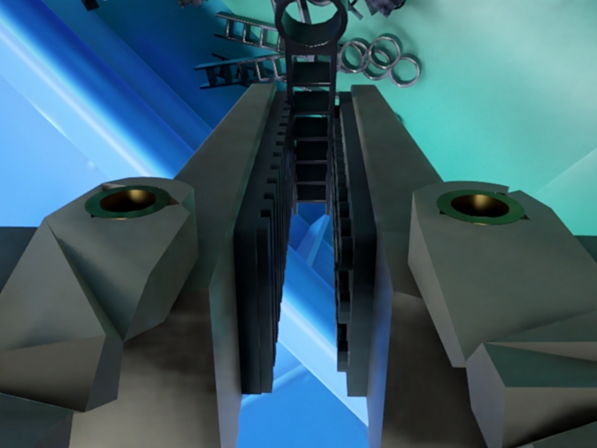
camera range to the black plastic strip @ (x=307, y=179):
11cm
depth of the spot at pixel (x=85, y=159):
24cm
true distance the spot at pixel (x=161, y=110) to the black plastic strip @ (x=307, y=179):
11cm
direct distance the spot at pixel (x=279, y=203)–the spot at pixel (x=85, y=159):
20cm
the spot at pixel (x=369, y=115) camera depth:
8cm
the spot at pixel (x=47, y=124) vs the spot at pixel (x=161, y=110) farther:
the spot at pixel (x=47, y=124)
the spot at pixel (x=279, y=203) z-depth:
7cm
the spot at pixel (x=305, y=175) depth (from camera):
11cm
